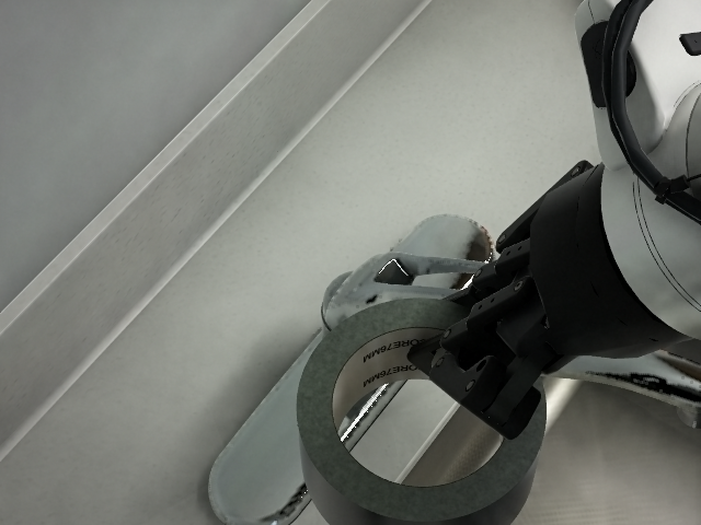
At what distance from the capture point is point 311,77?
37.25 inches

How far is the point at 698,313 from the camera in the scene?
475 mm

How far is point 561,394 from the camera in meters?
1.035

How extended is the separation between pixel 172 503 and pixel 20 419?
10.6cm

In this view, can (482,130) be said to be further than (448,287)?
Yes

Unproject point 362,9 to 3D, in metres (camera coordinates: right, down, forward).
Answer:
(0.008, -0.171, 0.959)

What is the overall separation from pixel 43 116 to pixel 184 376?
21.8 centimetres

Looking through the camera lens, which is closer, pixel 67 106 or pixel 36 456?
pixel 67 106

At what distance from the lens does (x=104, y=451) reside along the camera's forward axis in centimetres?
84.7

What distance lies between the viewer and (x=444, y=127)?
981 mm

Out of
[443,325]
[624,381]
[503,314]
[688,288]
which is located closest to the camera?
[688,288]

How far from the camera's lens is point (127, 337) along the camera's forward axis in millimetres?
890

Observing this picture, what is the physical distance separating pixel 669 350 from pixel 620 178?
1.861 ft

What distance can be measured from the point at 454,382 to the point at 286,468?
0.899ft

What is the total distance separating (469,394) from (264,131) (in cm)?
41.5

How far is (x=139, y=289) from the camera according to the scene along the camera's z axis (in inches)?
35.10

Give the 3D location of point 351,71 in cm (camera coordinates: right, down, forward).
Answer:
(0.0, -13.4, 99.7)

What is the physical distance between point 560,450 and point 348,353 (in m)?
0.419

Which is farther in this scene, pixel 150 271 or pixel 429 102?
pixel 429 102

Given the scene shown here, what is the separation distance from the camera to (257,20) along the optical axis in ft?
2.829

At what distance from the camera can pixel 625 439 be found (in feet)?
3.338

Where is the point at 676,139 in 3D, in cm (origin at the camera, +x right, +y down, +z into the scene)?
(10.6, -4.0, 45.9)

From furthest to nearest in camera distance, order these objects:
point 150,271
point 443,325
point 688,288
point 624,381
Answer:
point 150,271
point 624,381
point 443,325
point 688,288
